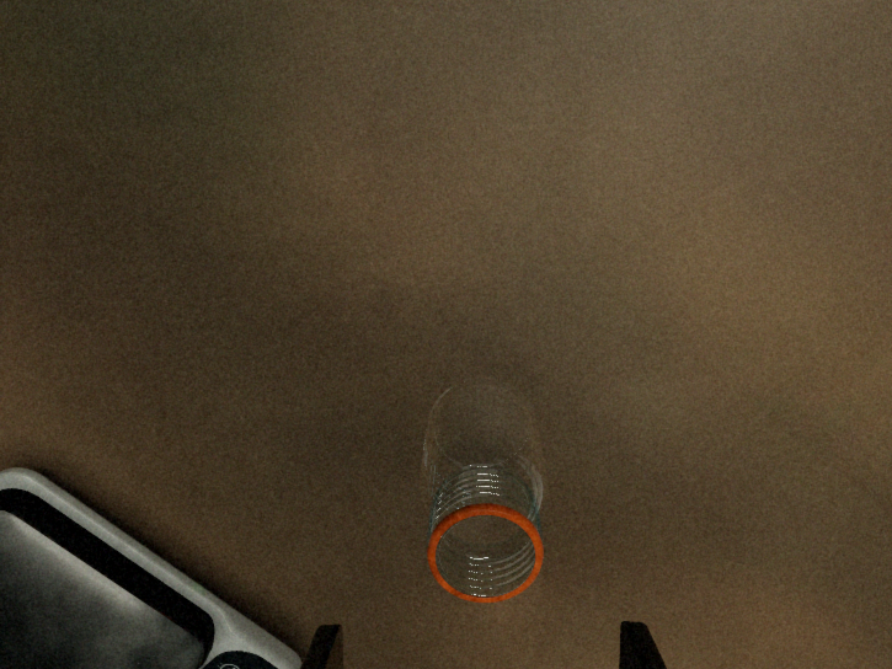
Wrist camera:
Q1. Calculate the end-effector-frame translation, excluding approach, that aligns the gripper with the clear glass bottle at x=496, y=497. [inches] Just the number. Count right and up as positive.
A1. [0.2, 0.7]

Q2. Which way is the surface at x=174, y=150, left or right of the gripper jaws?
A2. left

Q3. Along the approach vector, what's the offset from the TCP to the surface at x=255, y=528, in inches? Just the number.
A3. 6.3

Q4. The gripper must shift which way to line up with the surface at x=255, y=528, left or right?
A4. left

Q5. If the gripper moves 4.3 inches in the direction it points, is it still short of the clear glass bottle at x=496, y=497, or not?
A5. no

Q6. How far is the surface at x=572, y=96 displaced sideways from the gripper fingers, in inches? Just the number. Positive means right.
A6. 1.6

